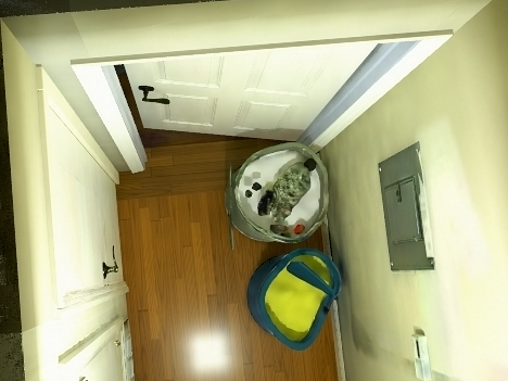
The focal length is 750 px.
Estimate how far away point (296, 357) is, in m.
3.842
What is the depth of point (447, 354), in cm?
218.1
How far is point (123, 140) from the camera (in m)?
2.936
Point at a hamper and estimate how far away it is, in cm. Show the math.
Pixel: (274, 207)
Edge pixels: (272, 146), (281, 242)
Size in the image = √((281 − 272)² + (242 − 146)²) = 96 px
Physical size ≈ 44.2 cm
Distance = focal length × physical size / size in the image = 750 × 44.2 / 96 = 345.3 cm
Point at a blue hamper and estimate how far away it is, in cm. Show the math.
Pixel: (283, 309)
Edge pixels: (269, 333), (316, 249)
Size in the image = √((316 − 269)² + (333 − 249)²) = 96 px
Physical size ≈ 43.2 cm
Distance = focal length × physical size / size in the image = 750 × 43.2 / 96 = 337.5 cm
